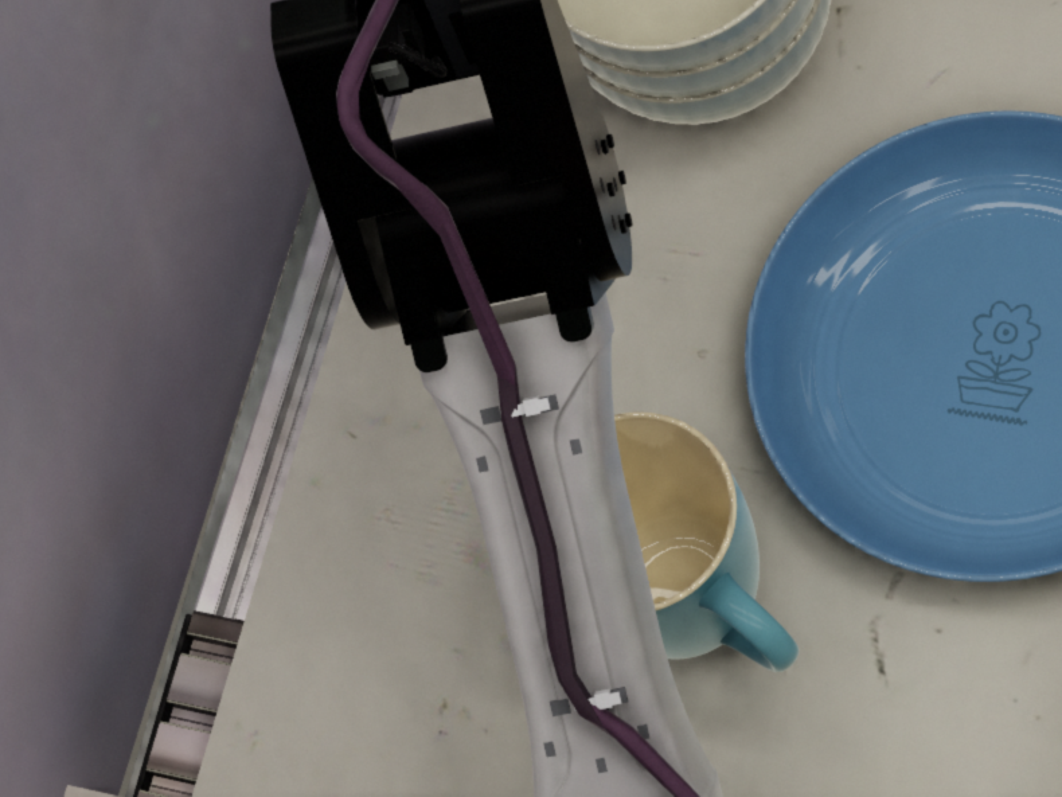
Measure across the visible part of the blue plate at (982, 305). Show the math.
True size ≈ 19.3 cm
Opposite edges: (960, 114), (960, 580)
Size in pixels = 580 - 114 = 466 px
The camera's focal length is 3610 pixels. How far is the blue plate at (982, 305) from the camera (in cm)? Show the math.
Distance from the camera = focal length × true size / size in pixels = 3610 × 19.3 / 466 = 149.5 cm
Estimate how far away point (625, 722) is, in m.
1.225
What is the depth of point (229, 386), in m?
1.566
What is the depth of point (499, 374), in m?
1.205
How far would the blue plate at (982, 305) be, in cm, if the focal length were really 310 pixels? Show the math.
Distance from the camera = focal length × true size / size in pixels = 310 × 19.3 / 466 = 12.8 cm
